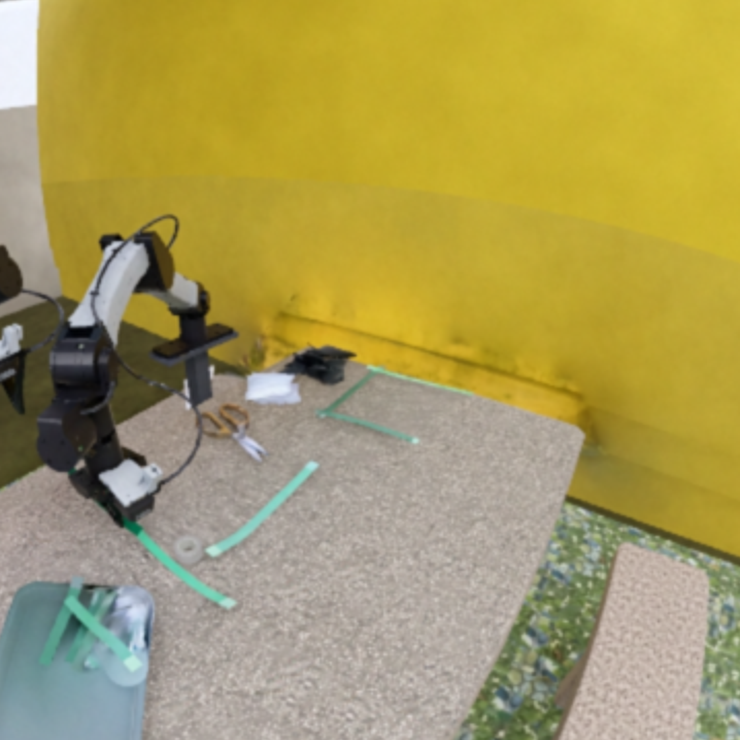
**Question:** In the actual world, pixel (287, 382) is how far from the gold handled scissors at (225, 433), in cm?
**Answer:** 22.1 centimeters

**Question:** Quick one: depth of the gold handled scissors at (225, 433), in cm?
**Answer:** 86.0 centimeters

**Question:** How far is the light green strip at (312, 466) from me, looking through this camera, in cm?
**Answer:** 79.4 centimeters

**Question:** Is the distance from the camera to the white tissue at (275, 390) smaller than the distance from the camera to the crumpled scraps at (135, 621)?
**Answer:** No

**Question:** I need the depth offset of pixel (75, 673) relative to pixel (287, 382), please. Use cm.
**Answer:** -64.1 centimeters

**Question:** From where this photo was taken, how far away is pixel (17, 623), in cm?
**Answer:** 42.6 centimeters

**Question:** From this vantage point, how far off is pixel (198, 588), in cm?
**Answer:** 55.0 centimeters

